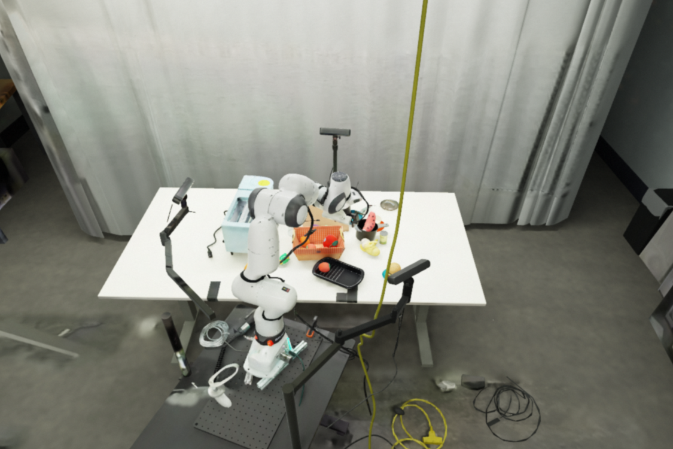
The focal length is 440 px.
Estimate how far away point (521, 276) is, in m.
3.28
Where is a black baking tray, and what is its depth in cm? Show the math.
Pixel: (343, 272)
Edge pixels: (315, 264), (361, 281)
Size in the image = sqrt((361 - 315)**2 + (281 - 264)**2) = 49 px
Physical size ~ 25.6 cm
Depth = focal length * physical size / size in the image = 440 * 25.6 / 49 = 229.9 cm
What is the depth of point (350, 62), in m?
2.68
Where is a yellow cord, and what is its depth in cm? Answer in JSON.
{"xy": [420, 41], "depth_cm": 97.6}
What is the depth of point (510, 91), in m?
2.88
